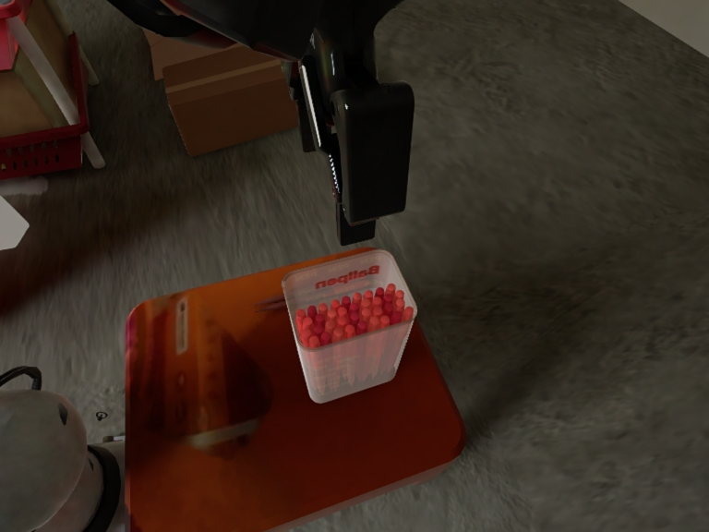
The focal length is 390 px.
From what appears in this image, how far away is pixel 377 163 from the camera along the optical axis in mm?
158

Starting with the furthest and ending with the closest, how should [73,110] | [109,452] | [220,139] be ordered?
1. [220,139]
2. [73,110]
3. [109,452]

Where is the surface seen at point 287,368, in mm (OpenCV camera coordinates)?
(-73, 111, 424)

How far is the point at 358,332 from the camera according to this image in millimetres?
305

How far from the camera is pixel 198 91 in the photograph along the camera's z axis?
0.881m

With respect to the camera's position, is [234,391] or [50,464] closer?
[50,464]

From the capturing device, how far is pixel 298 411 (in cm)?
39.8

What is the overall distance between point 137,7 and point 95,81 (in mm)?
1417

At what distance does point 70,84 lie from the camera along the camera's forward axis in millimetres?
973

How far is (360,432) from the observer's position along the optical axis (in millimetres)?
389

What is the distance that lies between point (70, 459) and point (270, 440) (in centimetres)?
16.2

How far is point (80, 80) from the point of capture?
35.45 inches

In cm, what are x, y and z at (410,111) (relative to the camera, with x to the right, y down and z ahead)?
(2.1, -5.8, 14.6)

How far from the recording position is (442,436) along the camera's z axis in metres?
0.389

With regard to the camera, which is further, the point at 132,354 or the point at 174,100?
the point at 174,100

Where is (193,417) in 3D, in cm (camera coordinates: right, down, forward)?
(-16.2, 15.2, 39.2)

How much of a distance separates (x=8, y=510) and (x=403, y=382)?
1.058 ft

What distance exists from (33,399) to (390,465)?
29.6cm

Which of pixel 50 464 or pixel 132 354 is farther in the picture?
pixel 132 354

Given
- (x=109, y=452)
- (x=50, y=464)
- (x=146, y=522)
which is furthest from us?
(x=109, y=452)

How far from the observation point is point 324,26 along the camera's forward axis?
5.74 inches

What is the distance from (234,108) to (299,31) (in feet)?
3.313

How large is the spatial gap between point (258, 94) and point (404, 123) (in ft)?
2.905
